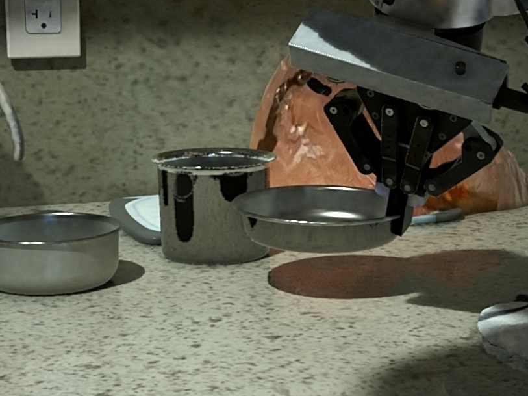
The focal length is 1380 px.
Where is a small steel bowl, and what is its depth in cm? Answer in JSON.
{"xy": [297, 221], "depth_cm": 96.2}
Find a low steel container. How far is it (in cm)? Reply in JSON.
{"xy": [58, 246], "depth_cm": 100.2}
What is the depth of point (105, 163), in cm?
136.8
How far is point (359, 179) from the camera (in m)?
1.25
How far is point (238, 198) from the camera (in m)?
1.03
